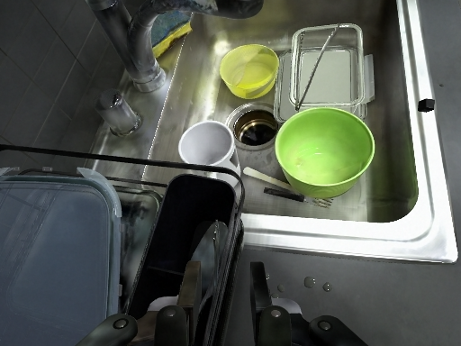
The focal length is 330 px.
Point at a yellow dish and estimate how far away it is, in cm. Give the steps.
Location: (242, 71)
Edges: (219, 71), (277, 71)
Size in the image = 277 - 219 = 58 px
Actual size ≈ 11.7 cm
Distance from the camera = focal length · actual size / size in the image = 330 · 11.7 / 58 = 66.6 cm
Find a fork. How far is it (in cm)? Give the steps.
Location: (268, 178)
Edges: (244, 168), (329, 208)
Size in the image = √((329 - 244)² + (208 - 168)²) = 94 px
Actual size ≈ 15.9 cm
Distance from the camera = focal length · actual size / size in the image = 330 · 15.9 / 94 = 55.8 cm
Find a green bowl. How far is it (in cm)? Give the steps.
Location: (327, 167)
Edges: (290, 183), (356, 116)
Size in the image = √((356 - 290)² + (183 - 116)²) = 94 px
Actual size ≈ 14.6 cm
Distance from the camera = focal length · actual size / size in the image = 330 · 14.6 / 94 = 51.3 cm
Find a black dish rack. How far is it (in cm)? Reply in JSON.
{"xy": [99, 156], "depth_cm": 33.8}
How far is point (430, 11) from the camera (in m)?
0.52
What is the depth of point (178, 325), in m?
0.12
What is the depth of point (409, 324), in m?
0.33
